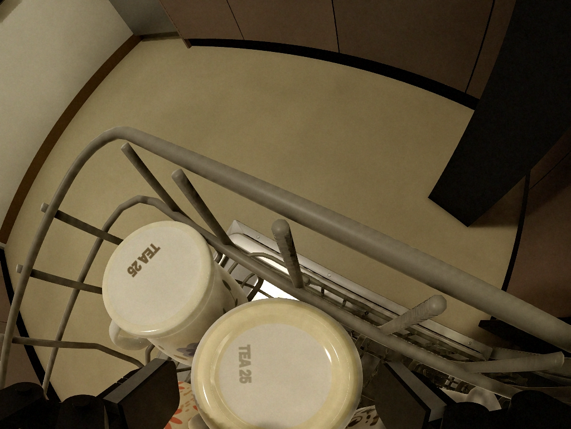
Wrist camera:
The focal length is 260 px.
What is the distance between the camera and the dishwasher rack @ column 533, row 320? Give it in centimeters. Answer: The dishwasher rack @ column 533, row 320 sits about 3.4 cm away.
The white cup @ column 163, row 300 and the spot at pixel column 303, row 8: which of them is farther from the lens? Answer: The spot at pixel column 303, row 8 is further.
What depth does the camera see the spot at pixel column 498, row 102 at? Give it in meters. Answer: 0.277 m from the camera.
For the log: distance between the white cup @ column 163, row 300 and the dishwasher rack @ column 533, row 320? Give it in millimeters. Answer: ~115 mm
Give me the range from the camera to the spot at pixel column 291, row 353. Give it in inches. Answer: Maybe 3.0 in.
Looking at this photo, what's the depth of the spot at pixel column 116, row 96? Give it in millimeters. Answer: I'd estimate 1261 mm.
